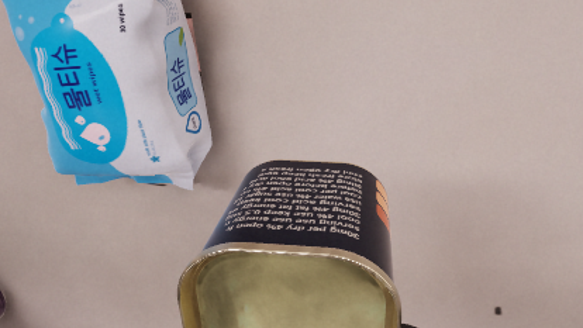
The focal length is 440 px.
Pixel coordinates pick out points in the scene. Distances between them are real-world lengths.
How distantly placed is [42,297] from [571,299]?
41.2cm

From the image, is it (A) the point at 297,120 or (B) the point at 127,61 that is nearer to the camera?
(B) the point at 127,61

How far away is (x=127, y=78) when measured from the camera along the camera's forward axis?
0.23m

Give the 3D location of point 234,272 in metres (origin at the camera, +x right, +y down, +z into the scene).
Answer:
(-0.013, 0.026, 0.115)

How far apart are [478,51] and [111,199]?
270 mm

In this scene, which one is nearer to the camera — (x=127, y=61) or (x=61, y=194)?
(x=127, y=61)

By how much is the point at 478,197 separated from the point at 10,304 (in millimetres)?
402

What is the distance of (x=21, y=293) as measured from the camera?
41.5 cm

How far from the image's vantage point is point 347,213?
120mm

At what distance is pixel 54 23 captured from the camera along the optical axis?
0.717 ft

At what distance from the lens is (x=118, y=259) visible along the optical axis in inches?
14.50

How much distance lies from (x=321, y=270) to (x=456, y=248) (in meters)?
0.21

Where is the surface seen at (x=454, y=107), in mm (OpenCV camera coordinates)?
(94, -33, 246)

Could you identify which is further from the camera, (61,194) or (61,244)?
(61,244)

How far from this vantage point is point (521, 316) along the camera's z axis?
0.30m

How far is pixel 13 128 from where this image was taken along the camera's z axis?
0.33 metres

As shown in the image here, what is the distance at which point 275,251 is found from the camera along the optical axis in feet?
0.35
